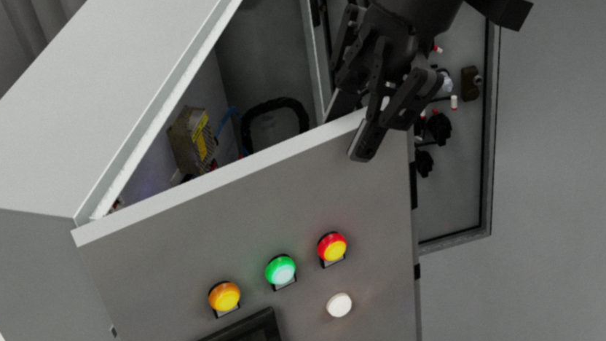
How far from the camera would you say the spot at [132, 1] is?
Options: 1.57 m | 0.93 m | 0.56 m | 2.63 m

0.93 m

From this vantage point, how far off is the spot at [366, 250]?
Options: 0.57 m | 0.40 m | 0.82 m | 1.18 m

0.82 m

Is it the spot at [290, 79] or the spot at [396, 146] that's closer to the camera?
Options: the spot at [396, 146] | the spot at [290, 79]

the spot at [396, 146]

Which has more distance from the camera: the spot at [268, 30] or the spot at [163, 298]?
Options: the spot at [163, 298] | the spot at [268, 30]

the spot at [268, 30]

